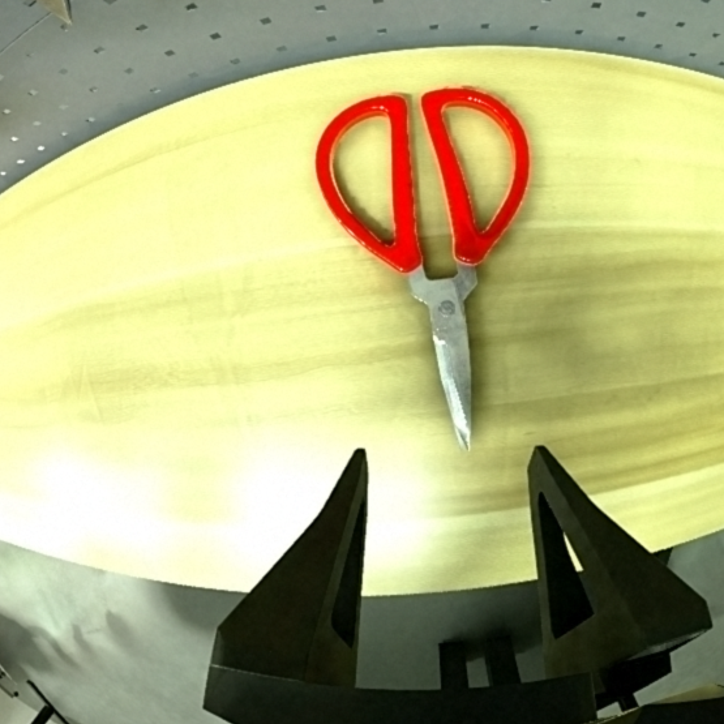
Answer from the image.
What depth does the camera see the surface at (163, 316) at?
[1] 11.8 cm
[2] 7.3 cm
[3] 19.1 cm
[3] 19.1 cm
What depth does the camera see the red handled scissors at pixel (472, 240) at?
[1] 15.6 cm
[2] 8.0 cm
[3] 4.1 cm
[1] 15.6 cm
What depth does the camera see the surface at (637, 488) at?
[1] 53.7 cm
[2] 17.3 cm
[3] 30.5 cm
[2] 17.3 cm
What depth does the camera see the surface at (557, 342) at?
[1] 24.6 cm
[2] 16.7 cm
[2] 16.7 cm
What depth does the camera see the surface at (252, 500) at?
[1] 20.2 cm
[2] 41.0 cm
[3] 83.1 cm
[1] 20.2 cm
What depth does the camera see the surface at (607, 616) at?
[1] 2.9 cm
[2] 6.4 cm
[2] 6.4 cm
